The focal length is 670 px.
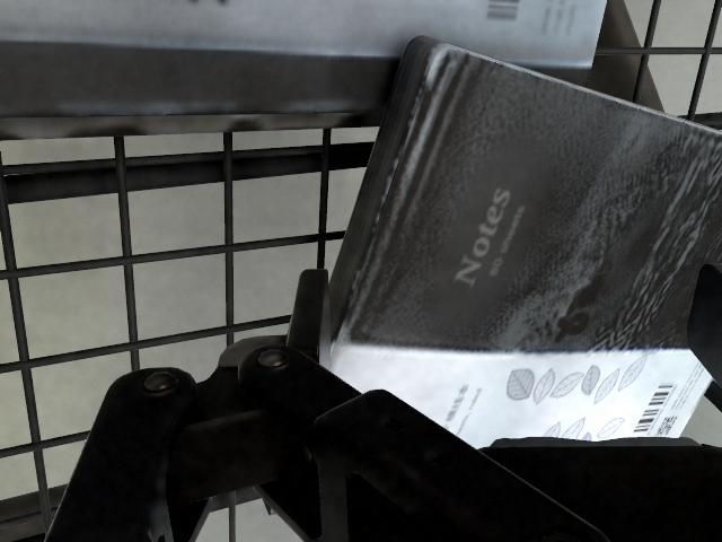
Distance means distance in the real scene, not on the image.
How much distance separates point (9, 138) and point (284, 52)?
0.061 meters

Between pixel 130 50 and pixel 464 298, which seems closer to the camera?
pixel 130 50

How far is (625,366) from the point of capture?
249 millimetres

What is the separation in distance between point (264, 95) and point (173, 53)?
0.022 meters

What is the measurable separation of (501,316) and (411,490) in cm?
12.0

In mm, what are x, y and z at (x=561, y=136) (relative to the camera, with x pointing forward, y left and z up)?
(170, -51, 34)

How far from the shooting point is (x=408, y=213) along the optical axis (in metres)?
0.160

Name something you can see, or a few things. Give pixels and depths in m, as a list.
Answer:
- black shopping cart (232, 165): 0.188 m

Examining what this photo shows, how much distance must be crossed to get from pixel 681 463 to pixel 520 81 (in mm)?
96

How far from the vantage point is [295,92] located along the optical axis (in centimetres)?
15.2

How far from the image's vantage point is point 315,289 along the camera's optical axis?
14.2cm

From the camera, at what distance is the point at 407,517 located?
0.085m

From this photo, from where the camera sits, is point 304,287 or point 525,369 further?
point 525,369

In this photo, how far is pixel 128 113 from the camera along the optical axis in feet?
0.460

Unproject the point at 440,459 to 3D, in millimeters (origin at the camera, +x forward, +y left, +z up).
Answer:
(85, -10, -24)

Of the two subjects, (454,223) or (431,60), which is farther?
(454,223)

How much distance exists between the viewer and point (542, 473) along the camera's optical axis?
0.090m

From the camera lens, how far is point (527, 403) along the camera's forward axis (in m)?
0.227
